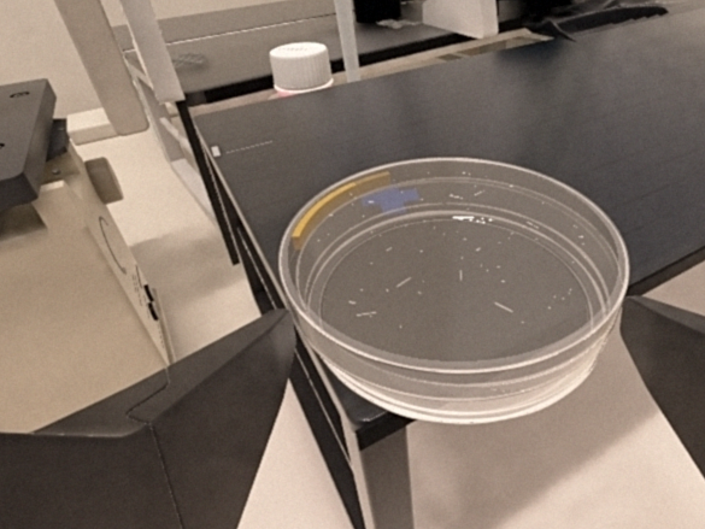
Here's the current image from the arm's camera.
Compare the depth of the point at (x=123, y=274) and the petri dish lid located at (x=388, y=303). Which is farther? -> the point at (x=123, y=274)
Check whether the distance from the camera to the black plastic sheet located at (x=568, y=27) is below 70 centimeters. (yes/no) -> yes
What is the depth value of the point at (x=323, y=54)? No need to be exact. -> roughly 30 centimeters
